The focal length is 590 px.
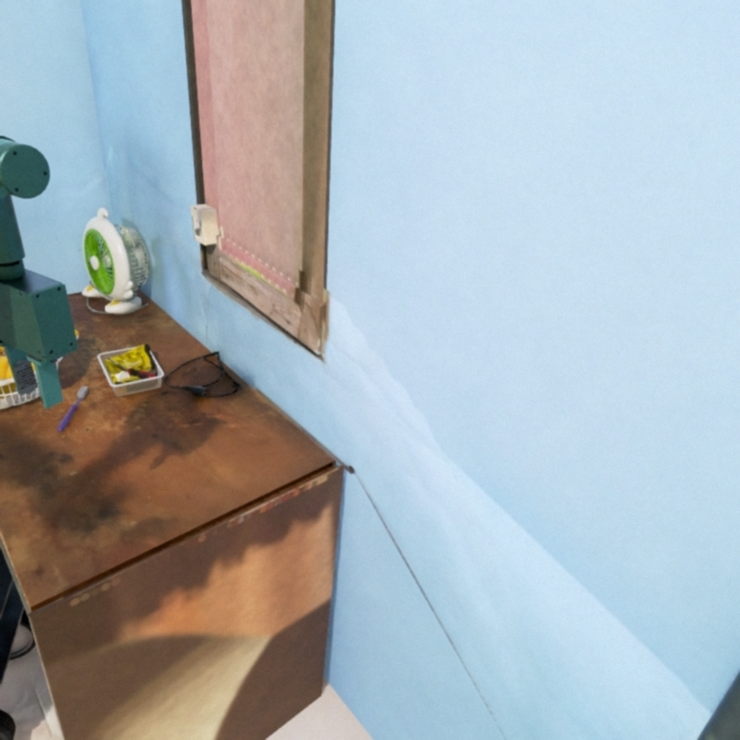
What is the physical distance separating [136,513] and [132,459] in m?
0.154

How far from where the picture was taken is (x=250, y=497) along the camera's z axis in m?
1.064

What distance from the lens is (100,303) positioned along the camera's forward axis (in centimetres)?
173.6

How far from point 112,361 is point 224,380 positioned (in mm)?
264

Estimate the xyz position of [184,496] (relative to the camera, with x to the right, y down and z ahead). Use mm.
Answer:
(-333, 228, 1053)

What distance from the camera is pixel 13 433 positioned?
1.175 metres

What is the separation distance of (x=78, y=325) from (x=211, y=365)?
17.23 inches

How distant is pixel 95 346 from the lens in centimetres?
150.7

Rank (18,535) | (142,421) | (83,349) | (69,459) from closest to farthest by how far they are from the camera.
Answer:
(18,535), (69,459), (142,421), (83,349)

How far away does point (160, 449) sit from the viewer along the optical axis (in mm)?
1164

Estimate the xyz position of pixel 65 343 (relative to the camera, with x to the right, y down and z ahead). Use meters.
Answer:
(-0.372, -0.032, 0.715)

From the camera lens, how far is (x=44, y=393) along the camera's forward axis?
29.94 inches

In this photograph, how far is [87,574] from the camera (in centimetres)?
89.1

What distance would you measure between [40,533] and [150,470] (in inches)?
8.25

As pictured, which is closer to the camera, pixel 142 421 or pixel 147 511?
pixel 147 511

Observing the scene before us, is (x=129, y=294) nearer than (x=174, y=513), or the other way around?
(x=174, y=513)

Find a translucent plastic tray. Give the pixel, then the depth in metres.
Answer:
(138, 384), 1.319 metres

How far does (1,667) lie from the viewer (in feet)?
4.089

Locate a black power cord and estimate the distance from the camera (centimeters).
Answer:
(202, 390), 132.5 centimeters
